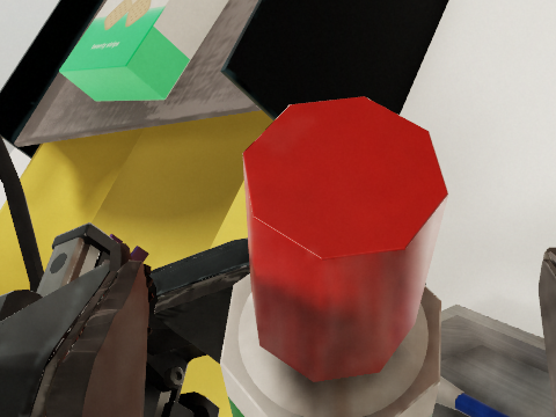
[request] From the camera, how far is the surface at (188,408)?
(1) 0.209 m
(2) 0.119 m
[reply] 1
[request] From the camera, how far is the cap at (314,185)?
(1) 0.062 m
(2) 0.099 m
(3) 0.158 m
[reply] 2
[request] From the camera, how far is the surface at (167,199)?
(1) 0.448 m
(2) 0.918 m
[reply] 1
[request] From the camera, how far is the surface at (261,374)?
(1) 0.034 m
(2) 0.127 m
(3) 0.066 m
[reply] 2
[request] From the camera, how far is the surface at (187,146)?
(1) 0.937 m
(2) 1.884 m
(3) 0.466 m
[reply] 3
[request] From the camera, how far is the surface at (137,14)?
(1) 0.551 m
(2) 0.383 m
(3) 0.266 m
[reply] 2
